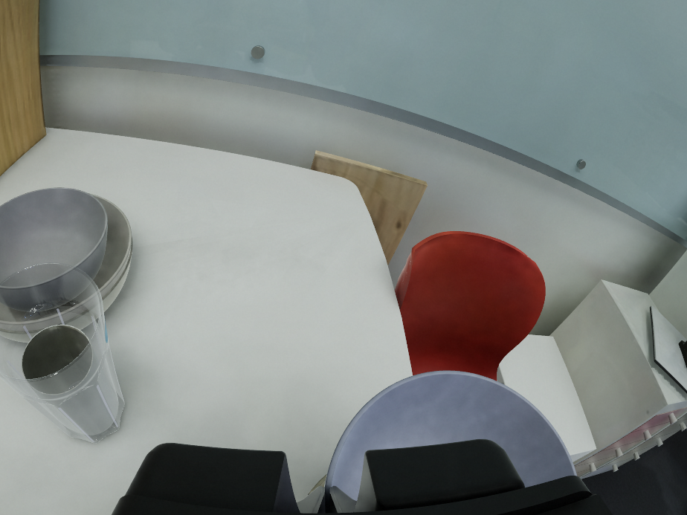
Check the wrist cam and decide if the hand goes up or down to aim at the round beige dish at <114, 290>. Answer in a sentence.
Head up to aim at the round beige dish at <114, 290>.
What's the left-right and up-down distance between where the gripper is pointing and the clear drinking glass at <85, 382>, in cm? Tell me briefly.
Just 15.2 cm left and 0.8 cm up.
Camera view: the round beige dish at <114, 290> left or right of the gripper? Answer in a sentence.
That's left.
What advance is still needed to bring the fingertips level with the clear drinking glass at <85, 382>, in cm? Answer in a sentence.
I'd say 6.0 cm.
